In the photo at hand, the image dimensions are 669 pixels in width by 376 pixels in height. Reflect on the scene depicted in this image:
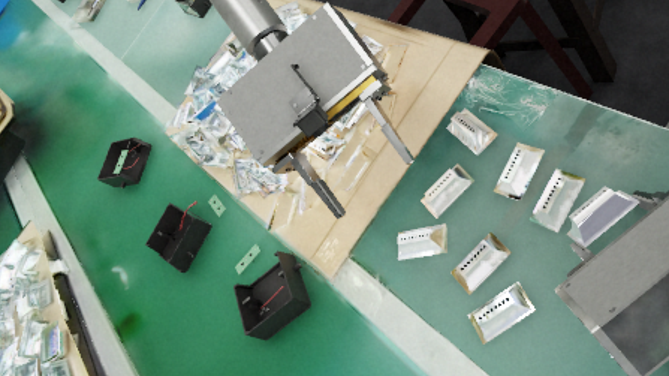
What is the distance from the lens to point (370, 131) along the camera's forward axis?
2.479 ft

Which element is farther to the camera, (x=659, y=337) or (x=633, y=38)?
(x=633, y=38)

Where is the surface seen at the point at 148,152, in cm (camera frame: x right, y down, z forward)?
(-35.1, -6.9, 109.2)

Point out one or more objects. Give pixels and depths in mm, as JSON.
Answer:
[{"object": "metal cover", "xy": [596, 216], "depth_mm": 472}, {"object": "black plastic case", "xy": [169, 240], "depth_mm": 939}]

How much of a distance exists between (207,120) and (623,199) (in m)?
0.717

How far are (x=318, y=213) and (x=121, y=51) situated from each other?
2.819ft

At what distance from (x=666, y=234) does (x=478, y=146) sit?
0.307 m

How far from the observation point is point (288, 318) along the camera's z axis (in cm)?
70.9

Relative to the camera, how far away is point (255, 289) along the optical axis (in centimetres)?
77.5

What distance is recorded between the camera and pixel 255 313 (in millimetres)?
748

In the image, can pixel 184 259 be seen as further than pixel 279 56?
Yes

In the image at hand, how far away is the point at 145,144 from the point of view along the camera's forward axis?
109.3 centimetres

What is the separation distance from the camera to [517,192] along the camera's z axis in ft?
1.919

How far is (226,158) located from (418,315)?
452 mm

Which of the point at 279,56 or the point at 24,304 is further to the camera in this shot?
the point at 24,304

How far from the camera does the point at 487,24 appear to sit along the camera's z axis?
111.8 cm

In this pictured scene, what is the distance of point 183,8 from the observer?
122.3cm

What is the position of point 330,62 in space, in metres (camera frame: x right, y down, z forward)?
(-0.004, -0.120, 0.526)
